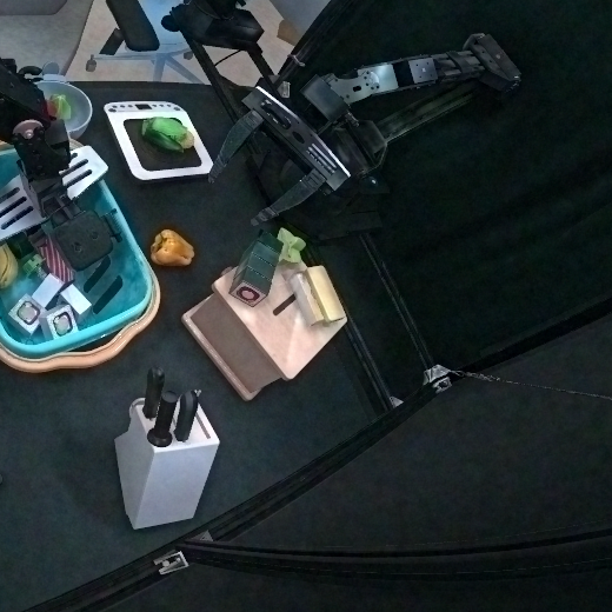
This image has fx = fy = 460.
* **pixel (316, 411) vs the yellow block seen at (328, 295) nearer:** The yellow block seen at (328, 295)
* **the wooden box seen at (241, 343) depth:** 56.7 centimetres
* **pixel (406, 283) range from camera:** 90.3 centimetres
* **pixel (265, 411) camera depth:** 63.1 centimetres
* **3D dist the wooden box seen at (241, 343) to pixel (569, 609):** 47.7 centimetres
